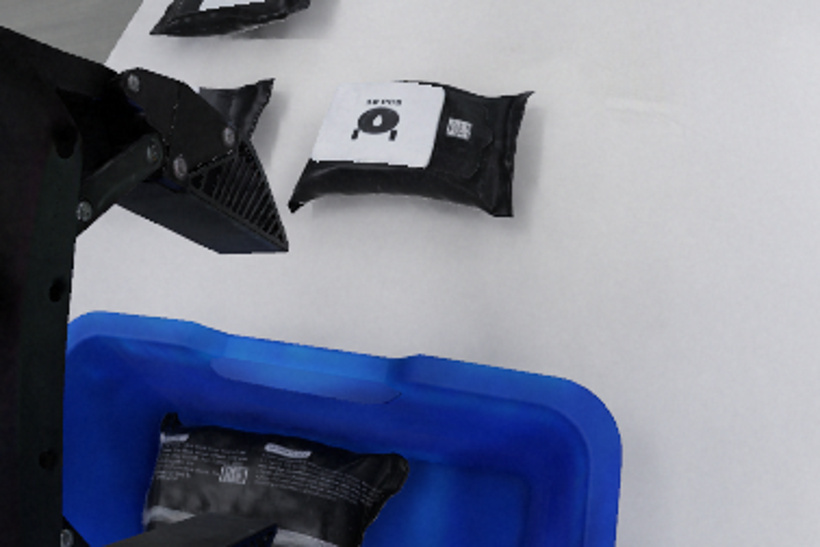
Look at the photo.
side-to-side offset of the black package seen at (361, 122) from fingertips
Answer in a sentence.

Measured left/right from the fingertips, the black package seen at (361, 122) sits 3 millimetres to the right.

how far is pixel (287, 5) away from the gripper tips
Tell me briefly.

Distance from the fingertips to pixel (287, 5): 285 millimetres.

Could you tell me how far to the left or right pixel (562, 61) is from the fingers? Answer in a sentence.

The side-to-side move that centers the gripper on pixel (562, 61) is 113 millimetres to the right.

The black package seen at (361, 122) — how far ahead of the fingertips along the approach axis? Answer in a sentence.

Along where the gripper points, the separation between its tips and the black package seen at (361, 122) is 87 millimetres.

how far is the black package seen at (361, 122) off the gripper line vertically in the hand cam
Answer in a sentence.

From the hand camera's perspective, the black package seen at (361, 122) is offset from the gripper centerline by 138 millimetres up.

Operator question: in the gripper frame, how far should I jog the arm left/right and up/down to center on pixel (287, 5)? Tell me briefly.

It's 67 millimetres to the left and 251 millimetres up.

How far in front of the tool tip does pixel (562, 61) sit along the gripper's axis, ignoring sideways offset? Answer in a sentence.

The axial distance from the jaws to pixel (562, 61) is 148 millimetres.

